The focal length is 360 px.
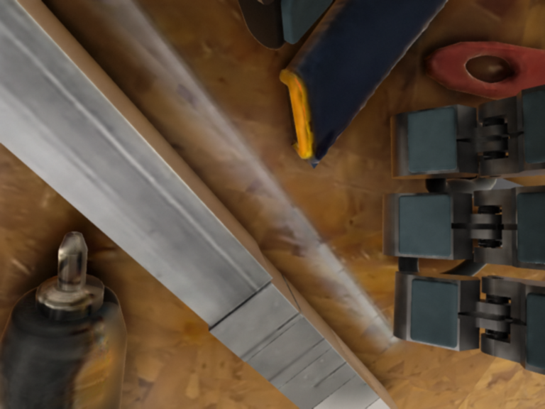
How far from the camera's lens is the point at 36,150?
10.7cm

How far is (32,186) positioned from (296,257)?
11.7cm

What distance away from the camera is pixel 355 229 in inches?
7.26

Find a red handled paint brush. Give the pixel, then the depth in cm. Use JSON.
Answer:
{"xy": [443, 72], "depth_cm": 16.0}

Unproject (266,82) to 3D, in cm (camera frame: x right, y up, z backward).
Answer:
(-0.2, 4.9, -14.8)

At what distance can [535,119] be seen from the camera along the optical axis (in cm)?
11.3

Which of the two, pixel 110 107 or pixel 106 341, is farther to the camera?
pixel 106 341

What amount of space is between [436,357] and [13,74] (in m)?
0.26

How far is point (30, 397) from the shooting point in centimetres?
12.3

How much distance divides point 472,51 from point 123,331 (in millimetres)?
189

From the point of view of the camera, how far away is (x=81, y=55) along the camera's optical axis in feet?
0.38

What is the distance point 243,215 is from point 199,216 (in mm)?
42

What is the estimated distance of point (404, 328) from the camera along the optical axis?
13.6cm

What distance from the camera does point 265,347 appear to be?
15.2 centimetres

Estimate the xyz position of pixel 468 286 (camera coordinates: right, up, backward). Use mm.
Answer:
(70, -29, -129)

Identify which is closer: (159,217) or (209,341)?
(159,217)

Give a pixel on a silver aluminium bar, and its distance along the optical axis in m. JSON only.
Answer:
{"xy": [154, 192], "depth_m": 0.119}

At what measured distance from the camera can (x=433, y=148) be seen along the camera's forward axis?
0.13m

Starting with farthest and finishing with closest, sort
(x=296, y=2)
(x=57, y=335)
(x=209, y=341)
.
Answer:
(x=209, y=341), (x=57, y=335), (x=296, y=2)
